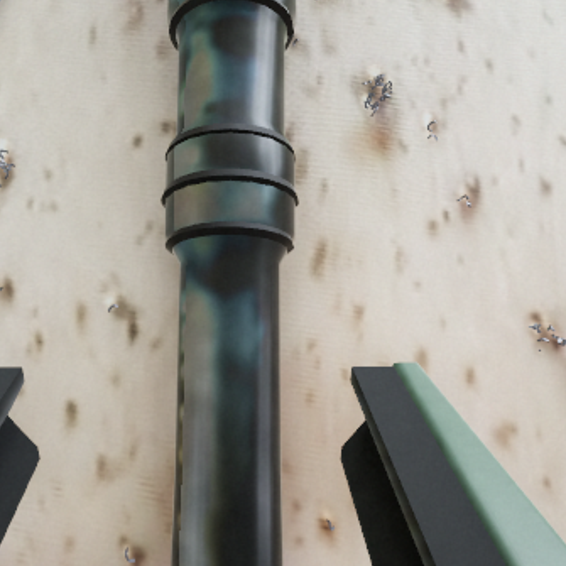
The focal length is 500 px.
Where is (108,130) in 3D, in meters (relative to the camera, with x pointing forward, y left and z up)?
(0.149, 0.054, 0.046)

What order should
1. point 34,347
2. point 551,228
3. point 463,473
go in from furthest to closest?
1. point 551,228
2. point 34,347
3. point 463,473

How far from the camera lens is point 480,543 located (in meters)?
0.06

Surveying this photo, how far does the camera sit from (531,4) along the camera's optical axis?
175 millimetres

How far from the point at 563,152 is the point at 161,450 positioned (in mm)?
143

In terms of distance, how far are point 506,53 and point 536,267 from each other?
71 millimetres

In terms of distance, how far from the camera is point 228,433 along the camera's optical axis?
0.340 feet

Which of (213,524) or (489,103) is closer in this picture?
(213,524)

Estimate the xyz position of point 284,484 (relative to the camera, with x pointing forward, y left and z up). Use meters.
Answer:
(0.125, 0.000, -0.050)

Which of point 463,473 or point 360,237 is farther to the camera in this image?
point 360,237

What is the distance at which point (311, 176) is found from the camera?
5.92 inches

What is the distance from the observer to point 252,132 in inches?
4.71

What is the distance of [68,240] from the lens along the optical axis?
5.41 inches

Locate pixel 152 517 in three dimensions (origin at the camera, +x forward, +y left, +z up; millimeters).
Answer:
(120, 33, -58)

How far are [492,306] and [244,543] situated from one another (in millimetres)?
90

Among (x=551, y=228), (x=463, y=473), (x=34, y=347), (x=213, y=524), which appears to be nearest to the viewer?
(x=463, y=473)

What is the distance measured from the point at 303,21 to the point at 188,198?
87mm

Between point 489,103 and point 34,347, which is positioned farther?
point 489,103

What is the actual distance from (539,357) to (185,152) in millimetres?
106

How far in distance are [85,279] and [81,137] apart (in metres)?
0.04

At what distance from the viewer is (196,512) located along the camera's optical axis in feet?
0.33

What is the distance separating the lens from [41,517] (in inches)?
4.60

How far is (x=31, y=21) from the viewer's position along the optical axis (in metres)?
0.16
